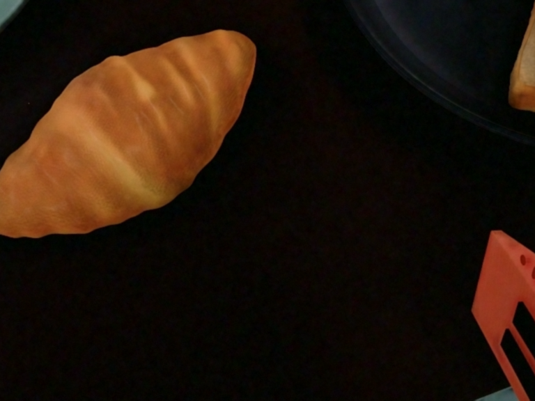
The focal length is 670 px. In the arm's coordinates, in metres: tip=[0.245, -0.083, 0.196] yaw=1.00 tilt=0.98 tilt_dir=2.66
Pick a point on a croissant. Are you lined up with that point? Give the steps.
Croissant: pixel (68, 168)
Going straight down, the gripper lands at: (259, 325)
Error right in the picture: about -0.079 m
Error up in the picture: about 0.061 m
Picture right, in the arm's axes = (cos(yaw), sin(yaw)) = (cos(1.00), sin(1.00)) = (0.540, 0.841)
Picture up, in the arm's axes = (-sin(yaw), cos(yaw)) = (-0.841, 0.540)
Move = error right * picture right + error up * picture up = -0.079 * (0.540, 0.841) + 0.061 * (-0.841, 0.540) = (-0.094, -0.033) m
Goal = tip + move = (0.245, -0.083) + (-0.094, -0.033) = (0.151, -0.116) m
Distance to move = sqrt((-0.094)^2 + (-0.033)^2) = 0.100 m
Lined up (within 0.02 m)? 0.100 >= 0.02, so no
